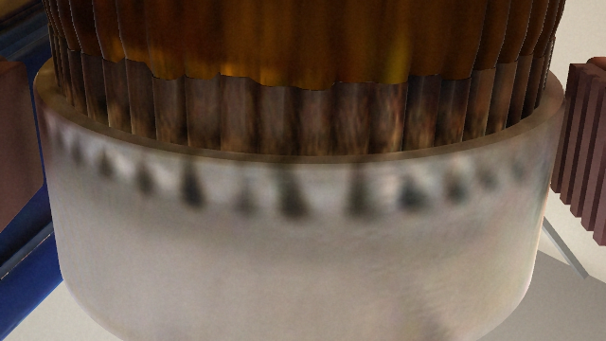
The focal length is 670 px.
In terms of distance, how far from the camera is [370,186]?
73 millimetres

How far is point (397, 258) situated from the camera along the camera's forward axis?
0.078 m

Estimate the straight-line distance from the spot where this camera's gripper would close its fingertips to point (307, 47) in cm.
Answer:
4.1

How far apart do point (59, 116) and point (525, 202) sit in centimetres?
6.1

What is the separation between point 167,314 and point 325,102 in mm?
34

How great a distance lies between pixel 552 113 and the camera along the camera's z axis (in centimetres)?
8.9

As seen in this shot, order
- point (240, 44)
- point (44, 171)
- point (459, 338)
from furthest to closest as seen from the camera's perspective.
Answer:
point (44, 171) → point (459, 338) → point (240, 44)

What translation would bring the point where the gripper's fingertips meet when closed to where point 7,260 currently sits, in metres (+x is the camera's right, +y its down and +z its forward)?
(-0.141, 0.054, 0.209)

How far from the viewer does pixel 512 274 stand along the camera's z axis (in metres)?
0.092

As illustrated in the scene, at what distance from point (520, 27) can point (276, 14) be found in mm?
30

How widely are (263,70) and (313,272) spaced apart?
0.024 m

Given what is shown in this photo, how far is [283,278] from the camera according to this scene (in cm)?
7.7

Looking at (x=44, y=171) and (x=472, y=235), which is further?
(x=44, y=171)

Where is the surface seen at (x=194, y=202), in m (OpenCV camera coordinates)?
(-0.012, 0.004, 0.075)

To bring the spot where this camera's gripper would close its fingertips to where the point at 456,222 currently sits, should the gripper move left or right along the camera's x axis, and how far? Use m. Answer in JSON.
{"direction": "right", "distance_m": 0.019}

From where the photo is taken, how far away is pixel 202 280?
3.11 inches

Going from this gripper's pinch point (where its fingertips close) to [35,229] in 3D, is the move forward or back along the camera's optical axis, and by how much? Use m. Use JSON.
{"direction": "forward", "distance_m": 0.227}

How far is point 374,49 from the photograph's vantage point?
70mm

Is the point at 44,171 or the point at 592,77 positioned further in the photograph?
the point at 44,171

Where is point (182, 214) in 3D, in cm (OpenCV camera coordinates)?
(-1.4, 0.5, 7.6)

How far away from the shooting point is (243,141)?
74 millimetres

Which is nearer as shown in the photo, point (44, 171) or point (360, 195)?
point (360, 195)

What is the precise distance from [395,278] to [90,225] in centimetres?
3.9

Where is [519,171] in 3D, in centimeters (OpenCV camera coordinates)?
(2.7, 0.0, 8.3)

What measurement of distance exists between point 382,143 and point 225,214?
0.019 meters

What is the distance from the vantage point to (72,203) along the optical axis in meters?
0.087

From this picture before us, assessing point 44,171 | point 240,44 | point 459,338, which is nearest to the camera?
point 240,44
